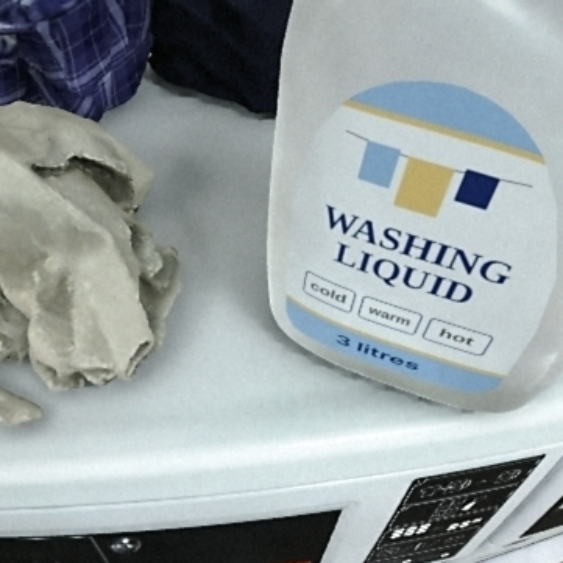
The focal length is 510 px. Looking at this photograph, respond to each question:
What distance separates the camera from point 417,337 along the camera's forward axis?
0.224 metres

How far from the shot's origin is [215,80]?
1.453 feet

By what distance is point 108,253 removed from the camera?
0.883ft

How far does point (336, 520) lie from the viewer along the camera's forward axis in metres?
0.311

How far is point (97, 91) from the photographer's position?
39.0 centimetres

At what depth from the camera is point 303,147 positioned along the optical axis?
187mm

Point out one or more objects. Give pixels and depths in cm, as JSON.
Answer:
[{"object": "white laundry detergent jug", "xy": [428, 81], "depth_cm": 14.6}]

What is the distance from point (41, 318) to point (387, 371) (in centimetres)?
17.6

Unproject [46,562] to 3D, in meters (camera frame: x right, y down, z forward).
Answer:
(-0.165, 0.193, 0.295)

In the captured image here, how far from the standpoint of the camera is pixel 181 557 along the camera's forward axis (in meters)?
0.316

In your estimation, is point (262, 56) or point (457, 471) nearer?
point (457, 471)

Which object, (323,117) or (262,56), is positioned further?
(262,56)

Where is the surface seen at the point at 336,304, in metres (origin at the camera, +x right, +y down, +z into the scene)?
(0.024, 0.010, 0.230)

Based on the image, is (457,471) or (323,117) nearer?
(323,117)

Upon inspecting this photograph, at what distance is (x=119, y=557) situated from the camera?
0.992 feet

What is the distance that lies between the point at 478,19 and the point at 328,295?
134 mm

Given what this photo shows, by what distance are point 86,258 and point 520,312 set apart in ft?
0.691

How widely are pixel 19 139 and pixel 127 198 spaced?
7.8cm
